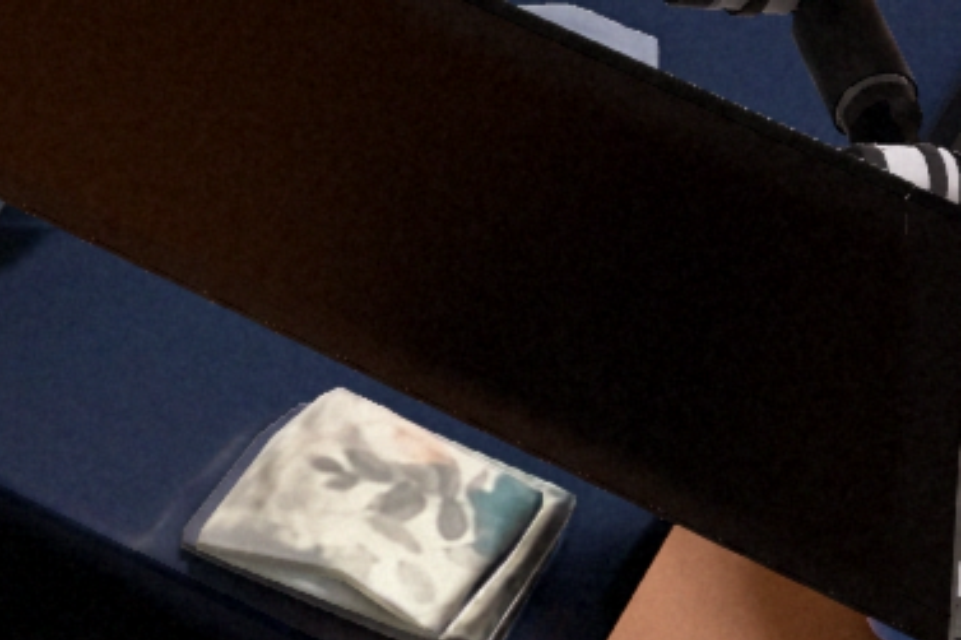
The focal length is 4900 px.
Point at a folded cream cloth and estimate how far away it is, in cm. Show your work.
Location: (393, 541)
Endpoints: (258, 461), (486, 581)
Apparent size = sqrt((486 - 258)^2 + (581 - 461)^2) = 258 px
Real size ≈ 24.2 cm
Depth = focal length * real size / apparent size = 4900 * 24.2 / 258 = 459.6 cm
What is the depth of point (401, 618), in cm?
438.8
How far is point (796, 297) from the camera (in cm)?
331.7
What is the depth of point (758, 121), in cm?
316.8
